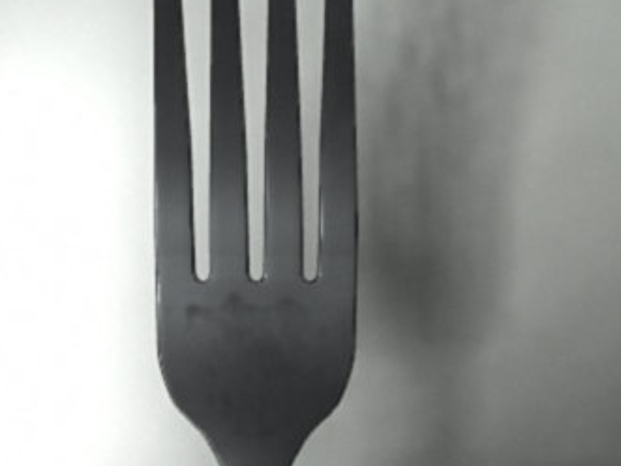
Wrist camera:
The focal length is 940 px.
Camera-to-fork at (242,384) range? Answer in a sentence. It's roughly 117 millimetres from the lens.
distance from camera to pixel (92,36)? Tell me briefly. Depth: 166 millimetres.
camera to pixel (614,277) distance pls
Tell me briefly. Maybe 169 millimetres.
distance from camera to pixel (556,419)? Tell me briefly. Roughly 170 millimetres.
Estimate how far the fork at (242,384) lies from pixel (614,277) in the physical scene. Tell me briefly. Looks like 82 millimetres.
